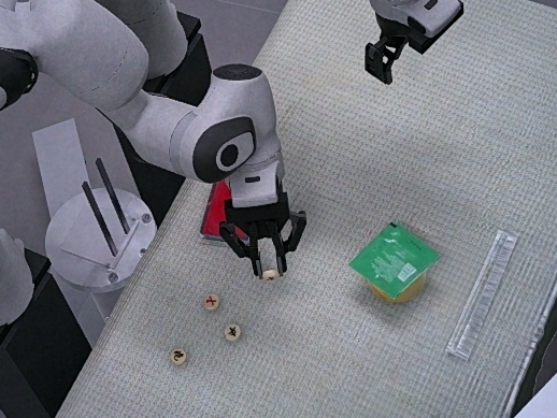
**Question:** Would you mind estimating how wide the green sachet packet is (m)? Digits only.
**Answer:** 0.10

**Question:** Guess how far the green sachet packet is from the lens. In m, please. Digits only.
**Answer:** 2.19

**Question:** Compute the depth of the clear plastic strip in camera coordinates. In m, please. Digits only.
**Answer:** 2.19

